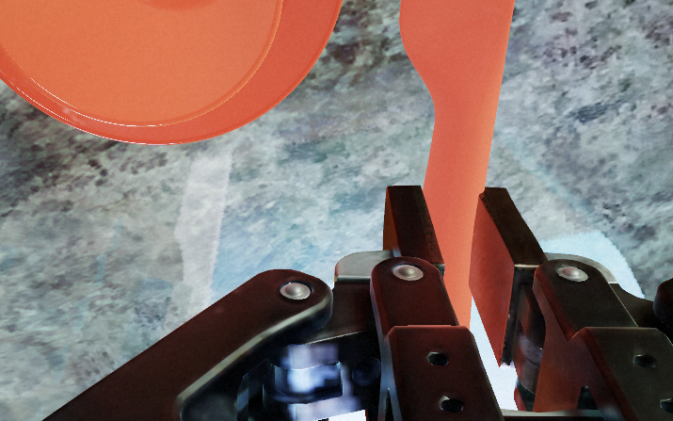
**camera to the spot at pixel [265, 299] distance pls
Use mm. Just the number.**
120

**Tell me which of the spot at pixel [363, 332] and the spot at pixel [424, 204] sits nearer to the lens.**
spot at pixel [363, 332]

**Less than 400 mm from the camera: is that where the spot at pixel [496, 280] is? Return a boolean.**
True

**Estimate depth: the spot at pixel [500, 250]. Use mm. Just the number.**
148

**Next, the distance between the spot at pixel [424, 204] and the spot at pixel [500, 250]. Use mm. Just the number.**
19

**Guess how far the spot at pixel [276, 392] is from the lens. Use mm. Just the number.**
127

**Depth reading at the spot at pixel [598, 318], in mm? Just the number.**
117

